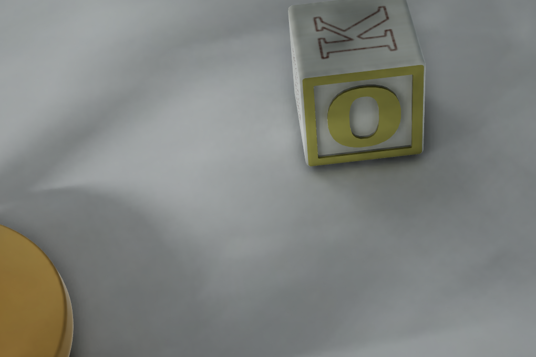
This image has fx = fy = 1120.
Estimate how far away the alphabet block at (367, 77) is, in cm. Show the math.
Physical span ≈ 3.3 cm
Opposite edges: (294, 86), (425, 71)
Span in pixels = sqrt((425 - 294)^2 + (86 - 71)^2) = 132 px
Depth = focal length * physical span / span in pixels = 1120 * 3.3 / 132 = 28.0 cm
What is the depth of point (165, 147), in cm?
29.9
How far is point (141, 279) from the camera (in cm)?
26.6
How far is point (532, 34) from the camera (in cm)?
31.8
